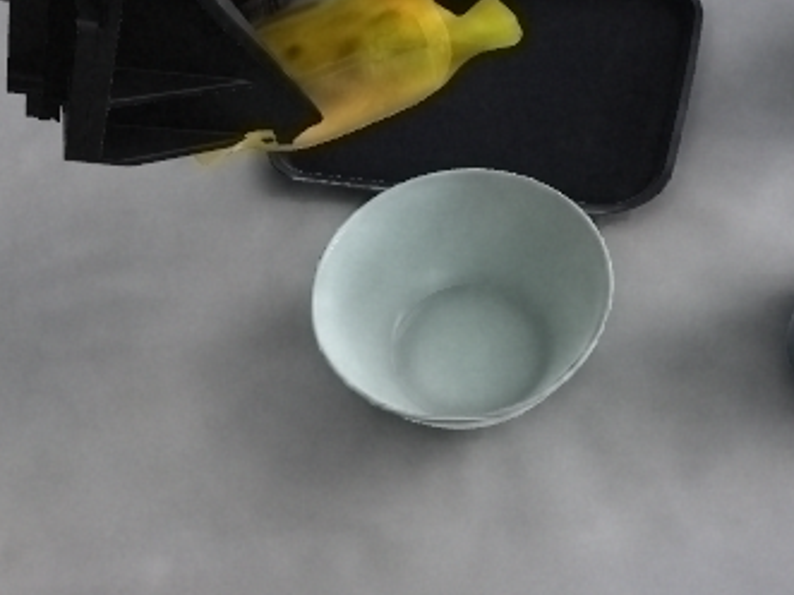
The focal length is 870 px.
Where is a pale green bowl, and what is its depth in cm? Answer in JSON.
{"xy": [480, 279], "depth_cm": 39.0}
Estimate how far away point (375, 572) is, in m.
0.35
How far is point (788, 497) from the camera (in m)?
0.32
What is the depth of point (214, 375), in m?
0.42
